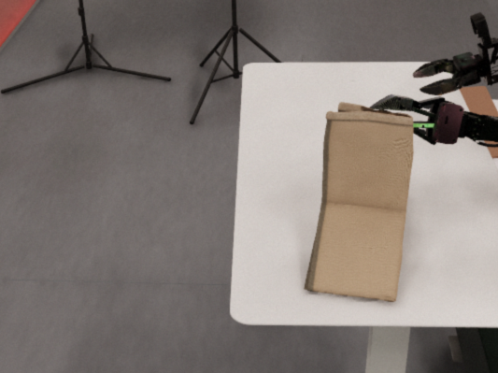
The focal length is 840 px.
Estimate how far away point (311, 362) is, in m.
2.545
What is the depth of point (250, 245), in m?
1.701
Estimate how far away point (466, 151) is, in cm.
201.7
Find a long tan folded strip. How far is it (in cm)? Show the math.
Position in the image: (378, 157)
Opposite edges: (350, 296), (373, 109)
Size in pixels = sqrt((373 - 350)^2 + (296 - 109)^2) = 188 px
Real size ≈ 35.9 cm
Depth = focal length * real size / size in pixels = 840 * 35.9 / 188 = 160.4 cm
